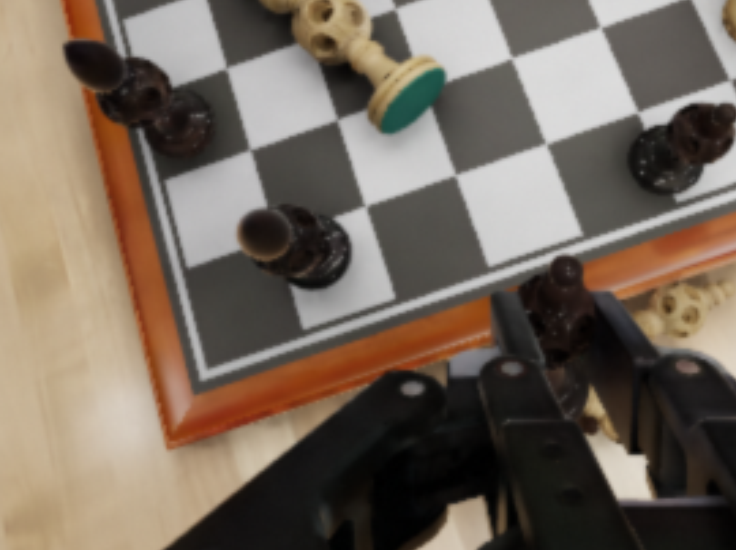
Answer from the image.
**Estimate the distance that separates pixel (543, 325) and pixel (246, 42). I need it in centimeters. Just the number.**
19.5

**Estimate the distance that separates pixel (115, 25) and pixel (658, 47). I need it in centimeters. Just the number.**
23.9

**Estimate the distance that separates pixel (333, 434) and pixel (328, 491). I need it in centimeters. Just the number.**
1.2

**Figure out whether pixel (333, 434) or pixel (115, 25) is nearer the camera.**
pixel (333, 434)

